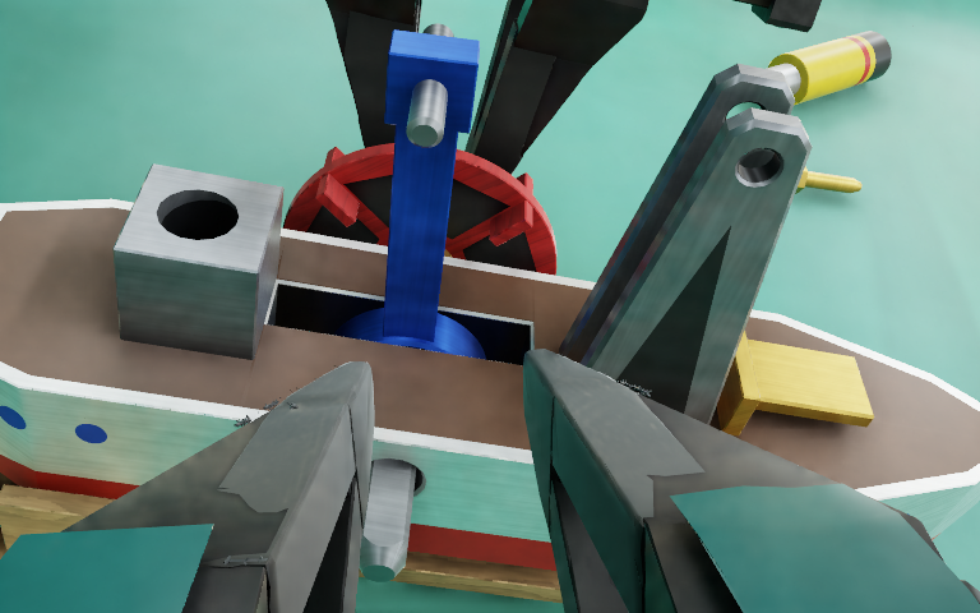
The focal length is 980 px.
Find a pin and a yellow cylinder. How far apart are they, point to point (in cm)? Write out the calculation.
Pin: at (824, 184), depth: about 37.1 cm
Yellow cylinder: at (801, 65), depth: about 40.7 cm
Gap across the image: about 5.4 cm
Depth gap = 40.7 - 37.1 = 3.6 cm
Distance = sqrt(gap across the image^2 + depth gap^2) = sqrt(5.4^2 + 3.6^2) = 6.5 cm
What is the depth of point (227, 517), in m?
0.09
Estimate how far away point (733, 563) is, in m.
0.07
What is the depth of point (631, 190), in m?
0.35
